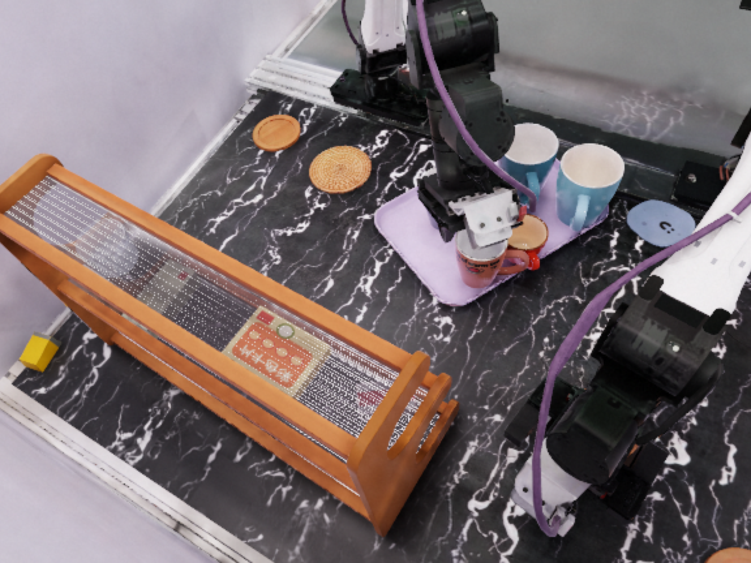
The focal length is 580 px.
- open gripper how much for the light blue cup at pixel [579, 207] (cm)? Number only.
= 7.9
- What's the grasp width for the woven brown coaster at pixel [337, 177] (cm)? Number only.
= 10.9
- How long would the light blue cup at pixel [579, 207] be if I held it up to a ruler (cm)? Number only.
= 12.2
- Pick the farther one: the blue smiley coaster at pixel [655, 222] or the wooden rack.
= blue smiley coaster
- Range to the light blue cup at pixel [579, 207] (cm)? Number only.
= 77.4
